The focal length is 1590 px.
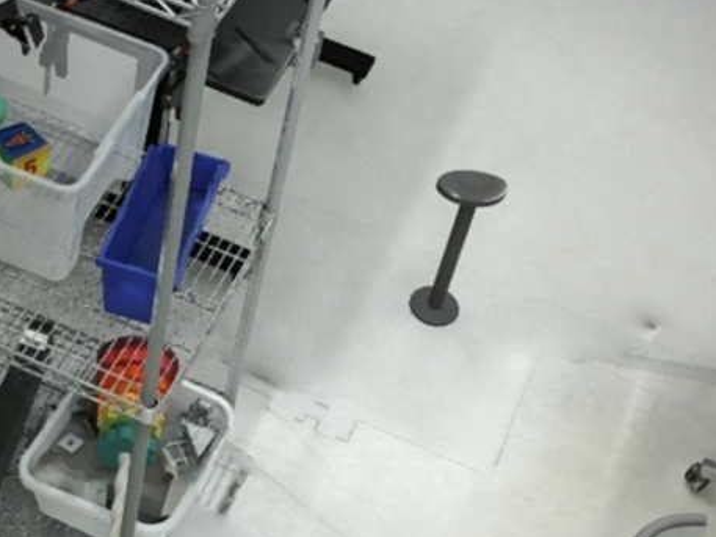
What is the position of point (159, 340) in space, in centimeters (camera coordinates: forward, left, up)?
(239.5, 30.0, -10.9)

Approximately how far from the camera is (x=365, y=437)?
345.7 cm

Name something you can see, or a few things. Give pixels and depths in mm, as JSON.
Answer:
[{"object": "long black box", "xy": [0, 429], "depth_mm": 3008}]

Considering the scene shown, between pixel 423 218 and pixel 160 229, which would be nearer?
pixel 160 229

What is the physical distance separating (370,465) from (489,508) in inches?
10.43

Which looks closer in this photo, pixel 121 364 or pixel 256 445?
pixel 121 364

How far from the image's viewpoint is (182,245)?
9.051 ft

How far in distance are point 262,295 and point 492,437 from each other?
2.028 ft

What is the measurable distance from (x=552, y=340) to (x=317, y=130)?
2.722 feet

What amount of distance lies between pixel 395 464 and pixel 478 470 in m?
0.182

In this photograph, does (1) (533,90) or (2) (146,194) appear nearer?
(2) (146,194)

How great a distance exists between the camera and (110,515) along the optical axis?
2.893 meters

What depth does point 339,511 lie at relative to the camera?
130.68 inches

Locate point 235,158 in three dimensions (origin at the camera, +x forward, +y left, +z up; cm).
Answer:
(395.1, 30.4, 27.3)

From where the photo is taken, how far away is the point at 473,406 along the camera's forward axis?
3571 mm

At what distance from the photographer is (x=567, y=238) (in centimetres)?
398.0

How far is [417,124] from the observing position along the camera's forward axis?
13.649 feet

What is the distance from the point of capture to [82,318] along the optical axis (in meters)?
3.526
